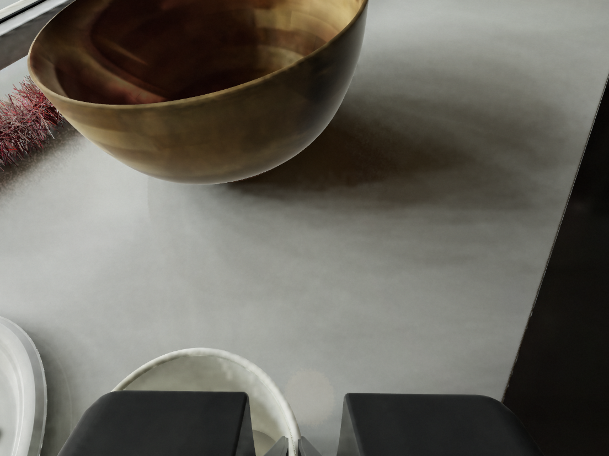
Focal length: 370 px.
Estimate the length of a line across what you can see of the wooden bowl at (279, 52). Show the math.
Real span ≈ 23.1 cm
Opposite edges: (48, 100), (363, 37)
Apparent span = √((363 − 48)² + (100 − 37)²) = 321 px
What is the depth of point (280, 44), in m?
0.464
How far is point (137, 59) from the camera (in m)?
0.445
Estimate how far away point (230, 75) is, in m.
0.484
